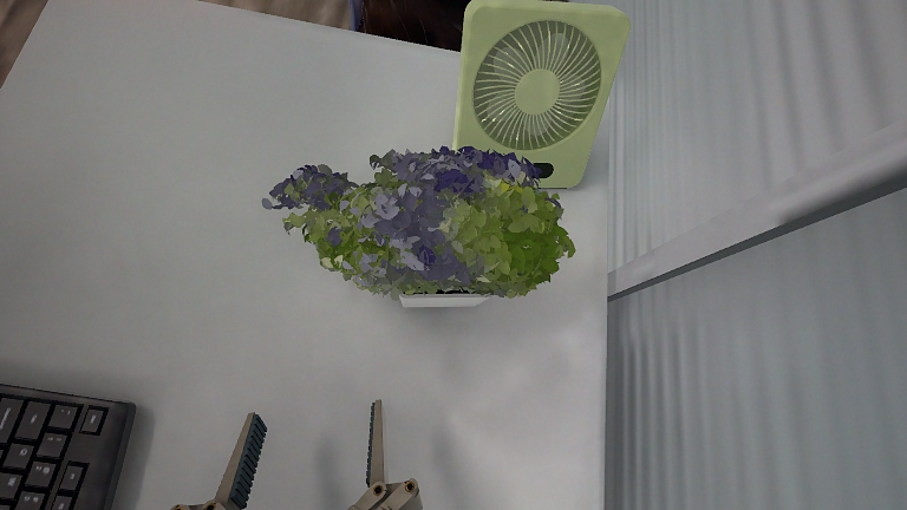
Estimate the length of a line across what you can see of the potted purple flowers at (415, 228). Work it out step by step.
Actual size ≈ 19.0 cm
Edges: (303, 237), (562, 218)
Size in pixels = √((562 - 303)² + (237 - 218)²) = 260 px
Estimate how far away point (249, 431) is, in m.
0.28
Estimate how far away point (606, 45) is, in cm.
35.3
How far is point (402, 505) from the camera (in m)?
0.24
